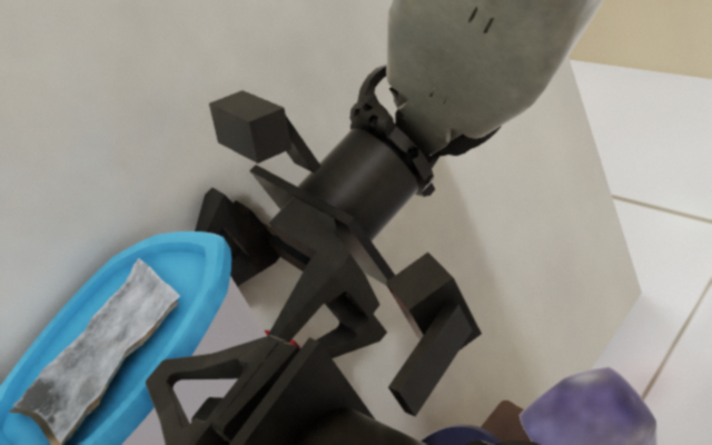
The grey rectangular sheet near (x=138, y=313) lies at roughly 44.6 cm from the camera.
The direct distance between the grey rectangular sheet near (x=138, y=313) and the spot at (x=621, y=381) works out to 37.1 cm.
Of the spot at (x=264, y=186) and the spot at (x=672, y=254), the one sitting further away is the spot at (x=672, y=254).
Relative to the camera, the spot at (x=179, y=235) sits at a depth of 47.9 cm.
From the lens, the spot at (x=3, y=366) is about 47.3 cm away.
The spot at (x=167, y=89) is at a depth of 50.3 cm.
Measured point to point, the spot at (x=672, y=254) and the spot at (x=167, y=89) are 74.7 cm apart.
